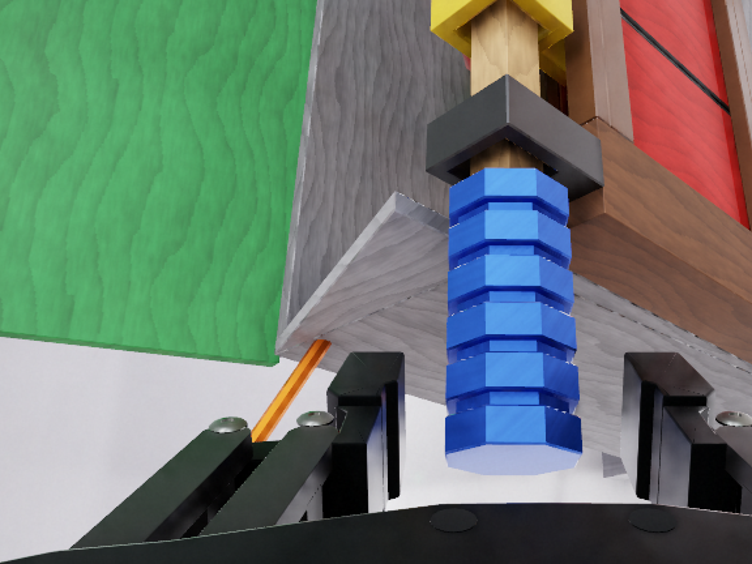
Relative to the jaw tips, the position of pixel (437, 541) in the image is lower.
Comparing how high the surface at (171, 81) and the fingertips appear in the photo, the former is higher.
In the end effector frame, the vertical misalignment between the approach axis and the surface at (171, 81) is 5 centimetres up.
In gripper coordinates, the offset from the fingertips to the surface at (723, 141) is 6 centimetres right, 4 centimetres up and 9 centimetres forward.
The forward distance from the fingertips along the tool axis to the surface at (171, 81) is 11 centimetres.
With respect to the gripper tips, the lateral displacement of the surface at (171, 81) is 9 centimetres left.
